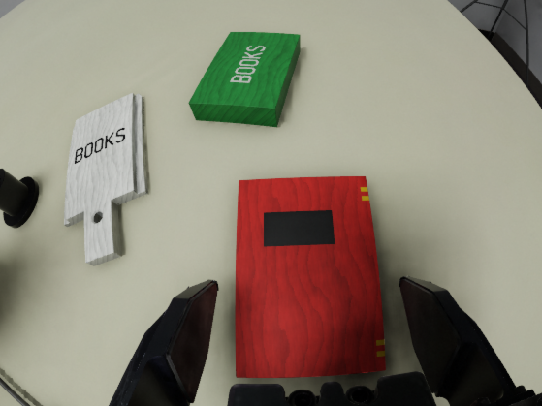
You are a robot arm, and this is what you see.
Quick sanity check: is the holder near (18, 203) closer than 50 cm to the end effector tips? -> yes
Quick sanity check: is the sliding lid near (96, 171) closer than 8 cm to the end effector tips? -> no
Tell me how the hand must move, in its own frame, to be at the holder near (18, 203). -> left 21.4 cm, then up 2.9 cm, then forward 5.1 cm
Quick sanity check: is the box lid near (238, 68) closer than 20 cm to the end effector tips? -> yes
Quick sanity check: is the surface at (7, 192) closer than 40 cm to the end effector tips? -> yes
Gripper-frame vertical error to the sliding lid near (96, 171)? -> up 4.2 cm
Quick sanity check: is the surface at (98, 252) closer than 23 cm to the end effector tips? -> yes
